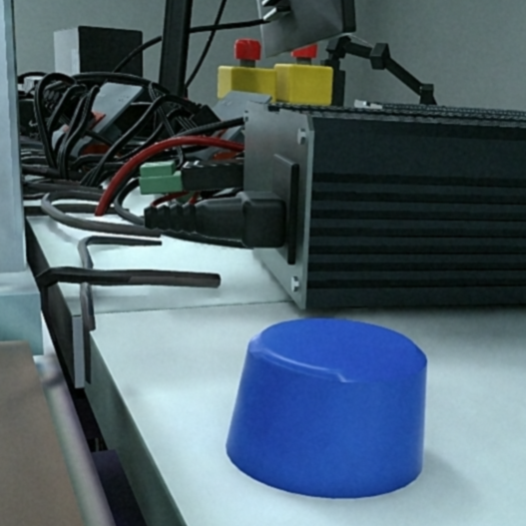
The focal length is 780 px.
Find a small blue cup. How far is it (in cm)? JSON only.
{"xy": [322, 440], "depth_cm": 13.9}
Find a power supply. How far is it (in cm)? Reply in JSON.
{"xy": [521, 223], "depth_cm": 25.6}
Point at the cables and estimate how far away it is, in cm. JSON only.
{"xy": [99, 175], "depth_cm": 45.0}
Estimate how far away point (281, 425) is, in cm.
14.1
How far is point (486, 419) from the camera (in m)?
0.178
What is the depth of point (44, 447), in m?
0.127
